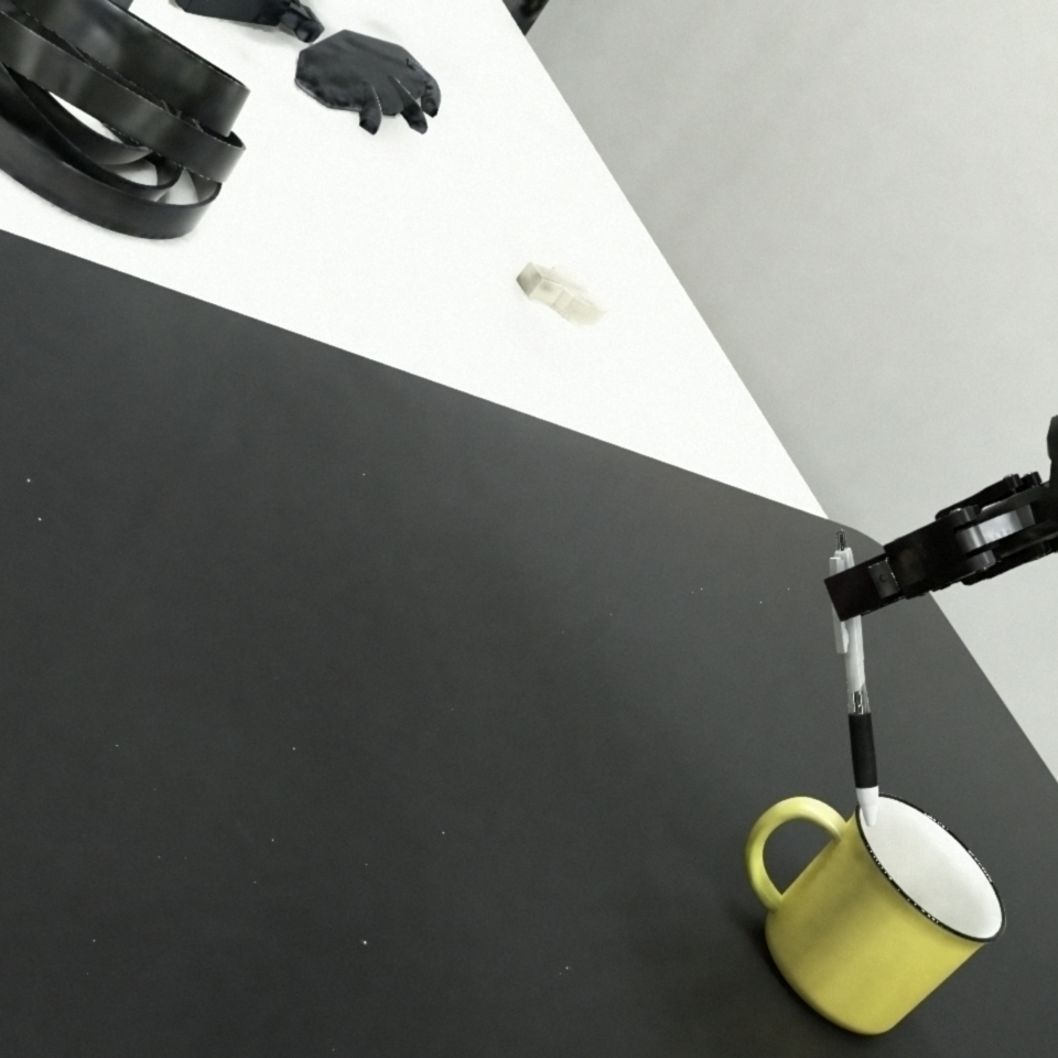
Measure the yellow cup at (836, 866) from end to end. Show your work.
Actual span ~ 11.8 cm
Edges: (782, 801), (937, 986)
Span in pixels = sqrt((937 - 782)**2 + (986 - 801)**2) = 241 px
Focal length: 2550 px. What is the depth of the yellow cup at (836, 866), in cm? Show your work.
Distance from the camera = focal length * actual span / span in pixels = 2550 * 11.8 / 241 = 124.9 cm
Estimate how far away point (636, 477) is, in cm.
164.5
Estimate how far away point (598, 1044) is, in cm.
113.6
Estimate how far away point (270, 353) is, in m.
1.451
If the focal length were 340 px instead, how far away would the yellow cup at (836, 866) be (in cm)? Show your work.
Distance from the camera = focal length * actual span / span in pixels = 340 * 11.8 / 241 = 16.6 cm
